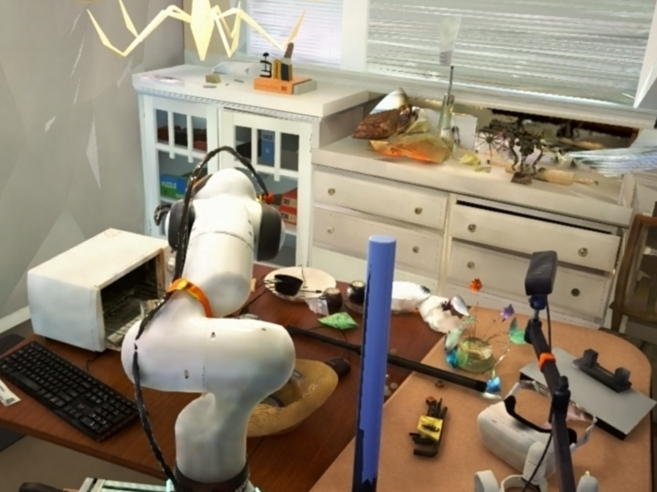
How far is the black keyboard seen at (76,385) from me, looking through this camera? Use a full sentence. The black keyboard seen at (76,385) sits 1.71 m from the camera.
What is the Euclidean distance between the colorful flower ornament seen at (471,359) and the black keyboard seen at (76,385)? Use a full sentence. The straight-line distance between the colorful flower ornament seen at (471,359) and the black keyboard seen at (76,385) is 0.98 m.
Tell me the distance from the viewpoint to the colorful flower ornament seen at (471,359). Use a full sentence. The z-distance from the camera to the colorful flower ornament seen at (471,359) is 1.88 m.
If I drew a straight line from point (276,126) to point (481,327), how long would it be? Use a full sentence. Point (276,126) and point (481,327) are 1.73 m apart.
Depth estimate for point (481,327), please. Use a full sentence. From the viewpoint of this photo, point (481,327) is 2.11 m away.
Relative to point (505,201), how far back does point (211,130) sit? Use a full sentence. With point (505,201) set to zero depth, point (211,130) sits at 0.65 m.
